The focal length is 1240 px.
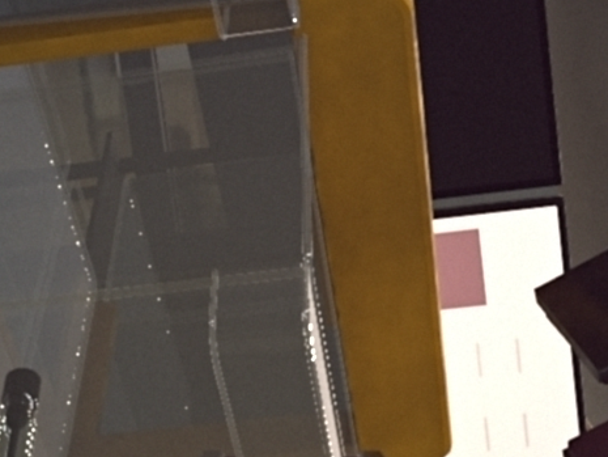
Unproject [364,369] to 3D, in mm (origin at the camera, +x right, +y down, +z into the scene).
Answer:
(14, 33, 285)

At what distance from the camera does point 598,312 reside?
0.709ft

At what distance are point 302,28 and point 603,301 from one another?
0.074 metres

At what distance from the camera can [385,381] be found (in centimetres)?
28.7

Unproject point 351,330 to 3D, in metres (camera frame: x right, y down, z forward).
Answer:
(0.011, 0.023, 0.277)

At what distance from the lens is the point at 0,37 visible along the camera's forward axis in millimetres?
237

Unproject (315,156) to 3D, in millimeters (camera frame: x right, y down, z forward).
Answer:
(2, -14, 248)

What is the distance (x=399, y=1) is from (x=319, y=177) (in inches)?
1.64

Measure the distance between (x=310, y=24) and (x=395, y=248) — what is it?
5.6 cm

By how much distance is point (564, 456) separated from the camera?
0.849ft

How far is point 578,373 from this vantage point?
177.4cm

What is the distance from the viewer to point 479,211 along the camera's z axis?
1.759 meters

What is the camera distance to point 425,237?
0.261 meters

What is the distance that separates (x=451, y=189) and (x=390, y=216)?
4.966ft

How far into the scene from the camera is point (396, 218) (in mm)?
258

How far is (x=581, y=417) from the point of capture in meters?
1.780
